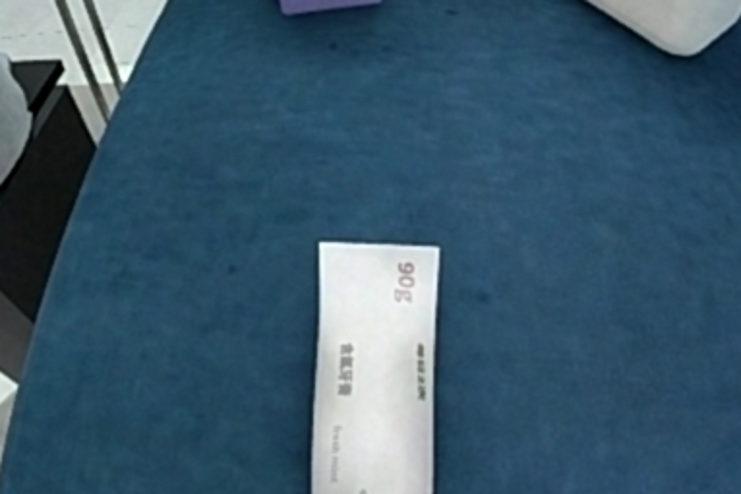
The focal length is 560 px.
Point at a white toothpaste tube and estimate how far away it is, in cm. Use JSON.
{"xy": [355, 475], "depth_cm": 17.9}
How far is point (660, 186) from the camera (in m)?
0.28
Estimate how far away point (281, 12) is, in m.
0.37
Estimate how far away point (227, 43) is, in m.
0.35
